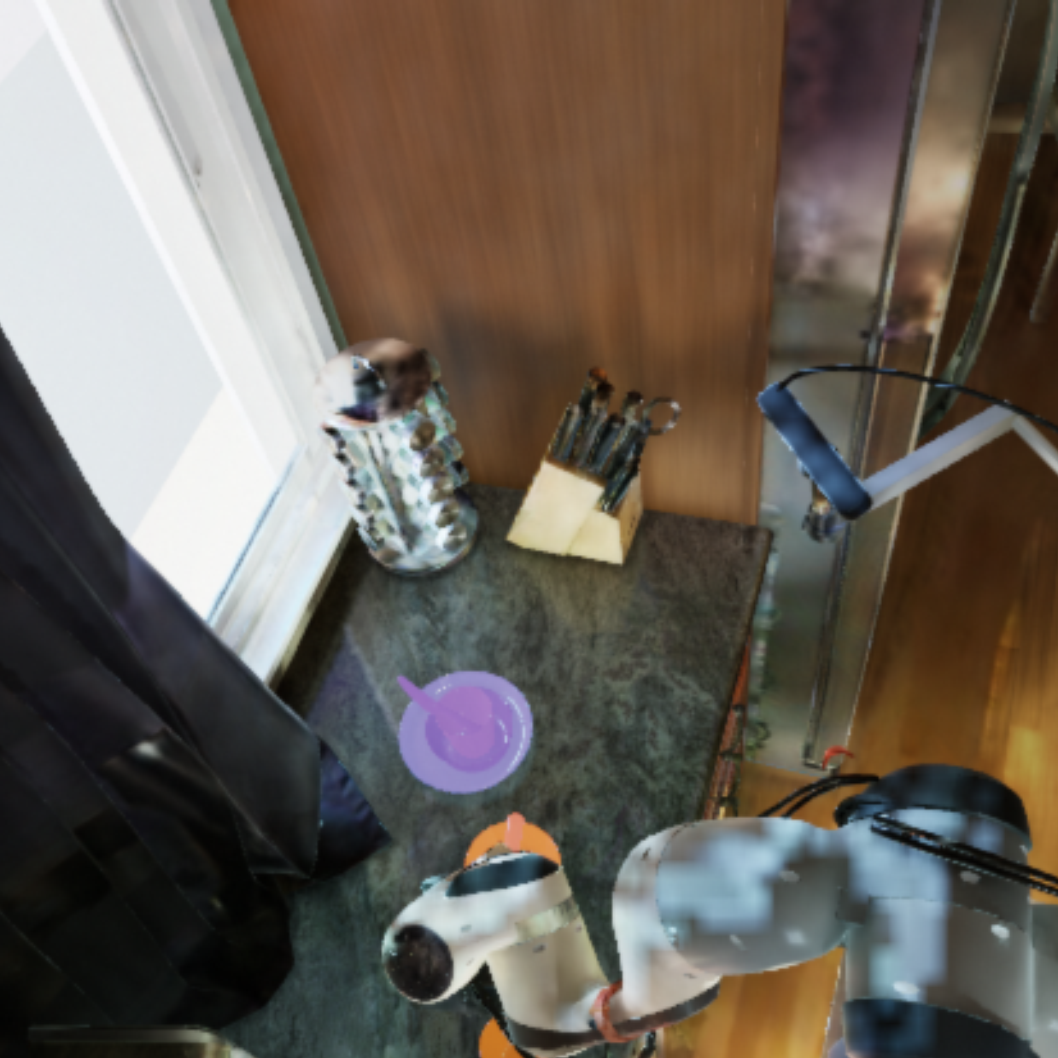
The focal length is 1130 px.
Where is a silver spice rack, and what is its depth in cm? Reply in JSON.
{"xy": [359, 400], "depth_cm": 149.2}
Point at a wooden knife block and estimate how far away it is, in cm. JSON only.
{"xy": [559, 529], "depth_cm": 164.0}
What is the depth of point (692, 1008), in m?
0.862
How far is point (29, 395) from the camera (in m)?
1.001
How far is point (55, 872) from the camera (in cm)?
115.1
